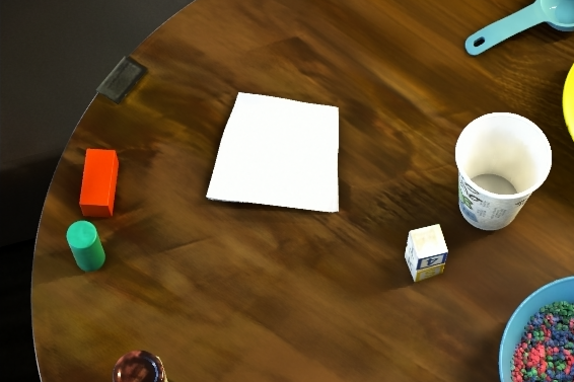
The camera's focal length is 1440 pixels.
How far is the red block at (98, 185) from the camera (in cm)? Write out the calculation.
Real size: about 6.6 cm
Opposite edges: (94, 216), (103, 150)
Apparent size = sqrt((103 - 94)^2 + (216 - 150)^2) = 67 px
Distance from the camera = focal length * real size / apparent size = 1440 * 6.6 / 67 = 141.9 cm
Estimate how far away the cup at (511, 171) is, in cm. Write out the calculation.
Real size: about 8.4 cm
Opposite edges: (458, 171), (549, 171)
Apparent size = 549 - 458 = 91 px
Distance from the camera = focal length * real size / apparent size = 1440 * 8.4 / 91 = 132.9 cm
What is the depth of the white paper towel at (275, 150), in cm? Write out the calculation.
Real size: about 11.8 cm
Opposite edges: (220, 145), (337, 157)
Apparent size = sqrt((337 - 220)^2 + (157 - 145)^2) = 118 px
Distance from the camera = focal length * real size / apparent size = 1440 * 11.8 / 118 = 144.0 cm
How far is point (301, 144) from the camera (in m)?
1.445
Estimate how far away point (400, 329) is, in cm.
138.1
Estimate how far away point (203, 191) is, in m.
1.434
